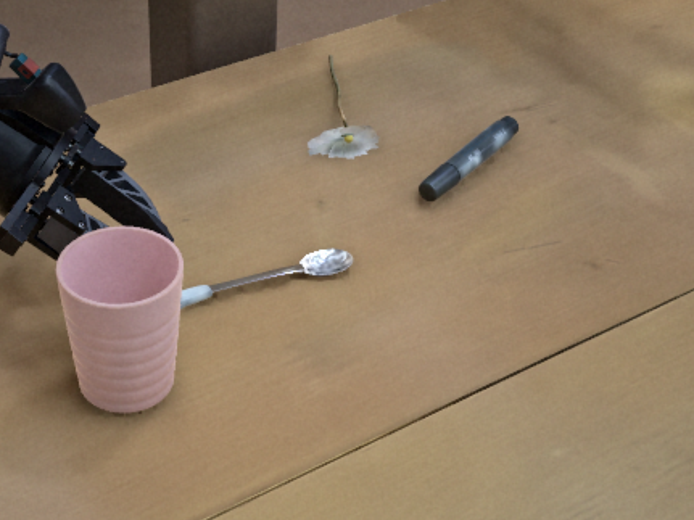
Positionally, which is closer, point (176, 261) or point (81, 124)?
point (176, 261)

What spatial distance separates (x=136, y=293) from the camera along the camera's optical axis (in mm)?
888

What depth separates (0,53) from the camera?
2.711ft

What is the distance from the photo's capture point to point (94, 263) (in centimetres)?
86.5

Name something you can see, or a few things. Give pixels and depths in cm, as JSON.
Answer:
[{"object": "pink cup", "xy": [113, 327], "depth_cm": 81.2}, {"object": "white daisy flower", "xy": [353, 136], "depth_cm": 111.3}, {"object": "long spoon", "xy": [316, 264], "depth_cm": 100.2}, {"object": "dark marker", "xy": [475, 150], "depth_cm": 110.3}]

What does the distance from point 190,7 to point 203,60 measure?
59 mm

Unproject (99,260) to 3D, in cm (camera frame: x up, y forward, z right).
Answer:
(0.0, 86.6, -16.4)

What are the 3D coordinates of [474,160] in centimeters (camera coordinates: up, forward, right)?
(8.3, 109.8, 10.5)

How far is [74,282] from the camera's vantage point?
0.856 metres

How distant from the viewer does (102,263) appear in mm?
869

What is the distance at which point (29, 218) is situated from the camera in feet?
2.881

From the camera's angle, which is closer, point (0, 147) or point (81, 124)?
point (0, 147)

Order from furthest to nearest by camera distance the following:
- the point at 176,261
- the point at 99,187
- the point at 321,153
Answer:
the point at 321,153, the point at 99,187, the point at 176,261

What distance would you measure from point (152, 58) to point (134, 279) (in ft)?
1.625

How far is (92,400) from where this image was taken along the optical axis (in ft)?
2.851

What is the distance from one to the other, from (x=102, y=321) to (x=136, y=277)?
0.252 ft

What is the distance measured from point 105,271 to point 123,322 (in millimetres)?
75

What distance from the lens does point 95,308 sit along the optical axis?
2.631 feet
